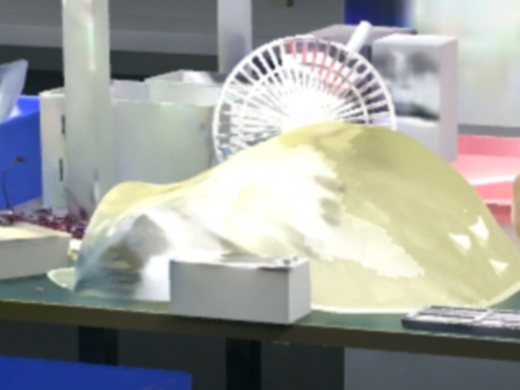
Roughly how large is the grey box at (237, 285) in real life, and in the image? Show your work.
Actual span ~ 16.2 cm
Opposite edges: (168, 282), (311, 290)
Apparent span = sqrt((311 - 168)**2 + (290 - 282)**2) = 143 px
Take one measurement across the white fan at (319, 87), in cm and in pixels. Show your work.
Actual span ~ 21.6 cm
Opposite edges: (213, 110), (380, 75)
Apparent span = sqrt((380 - 213)**2 + (110 - 75)**2) = 171 px
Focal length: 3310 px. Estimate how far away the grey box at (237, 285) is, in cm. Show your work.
Distance = focal length * actual span / apparent span = 3310 * 16.2 / 143 = 375.0 cm
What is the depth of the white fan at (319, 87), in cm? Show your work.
Distance = focal length * actual span / apparent span = 3310 * 21.6 / 171 = 418.1 cm
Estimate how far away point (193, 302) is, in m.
3.750
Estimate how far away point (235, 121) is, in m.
4.218
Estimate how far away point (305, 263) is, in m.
3.743
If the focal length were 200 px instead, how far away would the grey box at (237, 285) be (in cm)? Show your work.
Distance = focal length * actual span / apparent span = 200 * 16.2 / 143 = 22.7 cm
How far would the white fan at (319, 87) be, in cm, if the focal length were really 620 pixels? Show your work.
Distance = focal length * actual span / apparent span = 620 * 21.6 / 171 = 78.3 cm
